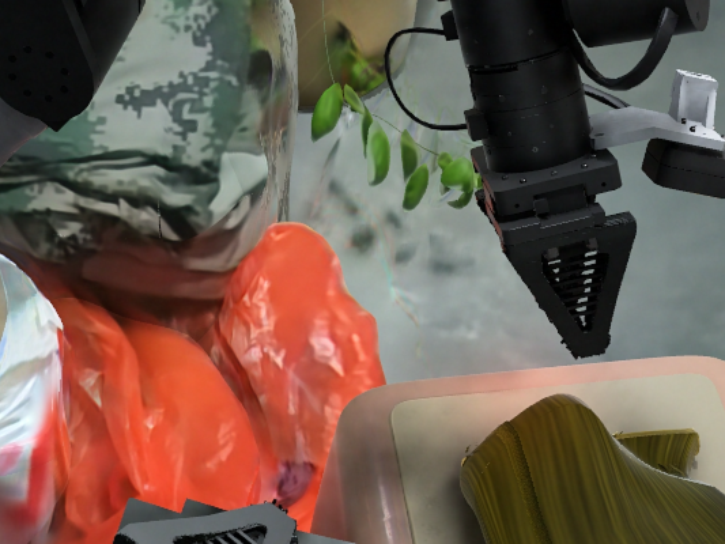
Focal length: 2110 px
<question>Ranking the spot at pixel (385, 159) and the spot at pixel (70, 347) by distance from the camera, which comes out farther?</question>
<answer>Between the spot at pixel (385, 159) and the spot at pixel (70, 347), the more distant from the lens is the spot at pixel (385, 159).</answer>
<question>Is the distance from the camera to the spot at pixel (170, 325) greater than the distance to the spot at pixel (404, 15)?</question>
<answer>No.</answer>
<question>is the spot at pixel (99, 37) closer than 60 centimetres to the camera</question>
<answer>No.</answer>
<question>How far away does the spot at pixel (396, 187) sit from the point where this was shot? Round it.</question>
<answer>The spot at pixel (396, 187) appears at a camera distance of 220 centimetres.</answer>
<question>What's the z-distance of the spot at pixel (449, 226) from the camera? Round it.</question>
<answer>The camera is separated from the spot at pixel (449, 226) by 215 centimetres.</answer>
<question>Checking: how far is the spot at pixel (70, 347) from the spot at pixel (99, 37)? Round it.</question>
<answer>Going straight from the spot at pixel (70, 347) to the spot at pixel (99, 37) covers 66 centimetres.</answer>
